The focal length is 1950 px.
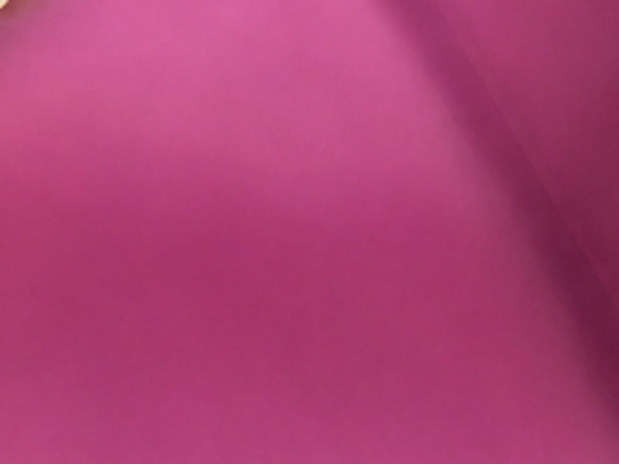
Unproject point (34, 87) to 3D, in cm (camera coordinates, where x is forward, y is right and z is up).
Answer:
(22.5, -3.2, 1.7)

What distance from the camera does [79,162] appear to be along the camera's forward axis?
0.224m

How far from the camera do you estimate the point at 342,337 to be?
0.757 ft

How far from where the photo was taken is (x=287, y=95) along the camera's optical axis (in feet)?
0.788

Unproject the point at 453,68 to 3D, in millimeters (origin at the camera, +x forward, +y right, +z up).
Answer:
(251, 18, 21)

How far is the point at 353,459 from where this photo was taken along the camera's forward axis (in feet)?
0.736

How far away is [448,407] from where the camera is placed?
9.19 inches

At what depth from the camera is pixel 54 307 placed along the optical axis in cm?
21.5

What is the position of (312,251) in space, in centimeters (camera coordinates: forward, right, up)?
(23.4, 0.0, -0.2)

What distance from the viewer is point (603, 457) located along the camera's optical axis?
241 mm

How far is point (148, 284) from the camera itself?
222mm

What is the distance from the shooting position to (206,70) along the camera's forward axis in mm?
236
